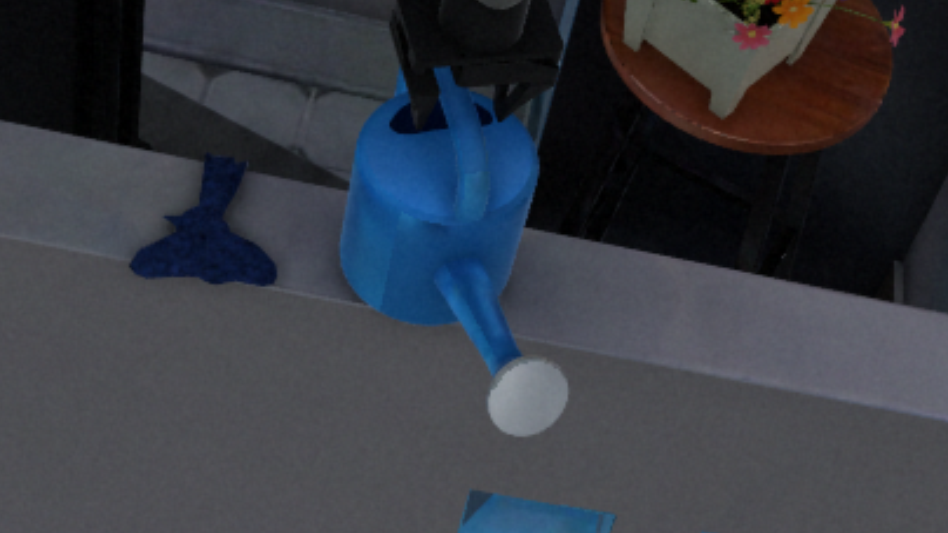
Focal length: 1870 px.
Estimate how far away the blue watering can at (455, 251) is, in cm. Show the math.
True size: about 13.3 cm
Opposite edges: (342, 266), (518, 244)
Size in the image = sqrt((518 - 342)^2 + (266 - 244)^2) = 177 px
Depth = focal length * true size / size in the image = 1870 * 13.3 / 177 = 140.5 cm
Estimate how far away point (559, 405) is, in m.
1.222
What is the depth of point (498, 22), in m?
1.211
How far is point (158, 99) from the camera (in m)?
2.257
